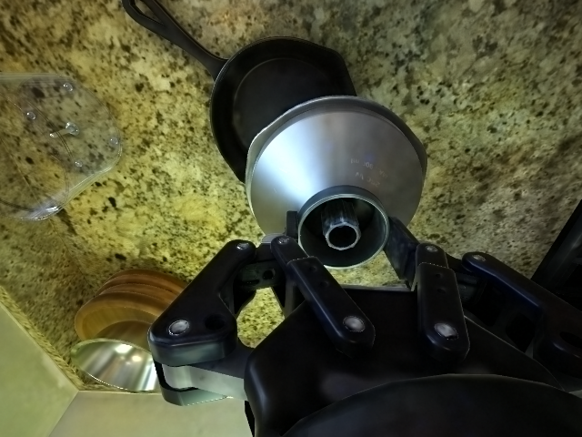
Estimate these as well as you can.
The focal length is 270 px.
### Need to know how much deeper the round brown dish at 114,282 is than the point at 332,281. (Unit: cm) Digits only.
32.4

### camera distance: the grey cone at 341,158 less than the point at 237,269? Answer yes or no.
No

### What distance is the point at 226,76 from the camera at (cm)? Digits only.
26.3

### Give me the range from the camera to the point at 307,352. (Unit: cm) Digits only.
7.2

